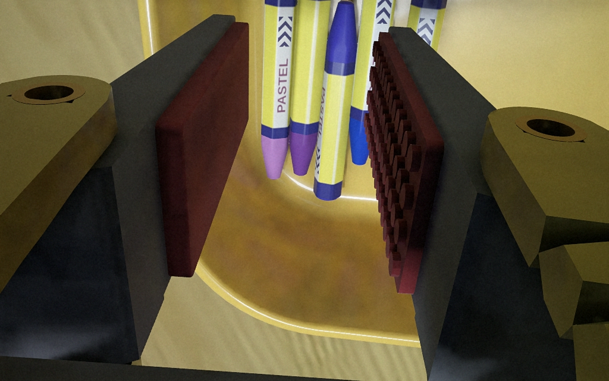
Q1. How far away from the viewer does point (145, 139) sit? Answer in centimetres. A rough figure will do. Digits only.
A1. 5

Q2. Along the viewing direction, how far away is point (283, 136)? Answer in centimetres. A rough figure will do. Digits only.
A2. 19

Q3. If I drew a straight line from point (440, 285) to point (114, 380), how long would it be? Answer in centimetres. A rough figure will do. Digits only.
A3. 4

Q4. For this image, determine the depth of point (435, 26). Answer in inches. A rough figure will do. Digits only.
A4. 7

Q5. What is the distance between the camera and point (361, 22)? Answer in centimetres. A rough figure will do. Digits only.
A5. 17

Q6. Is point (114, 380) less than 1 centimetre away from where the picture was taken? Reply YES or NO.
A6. NO

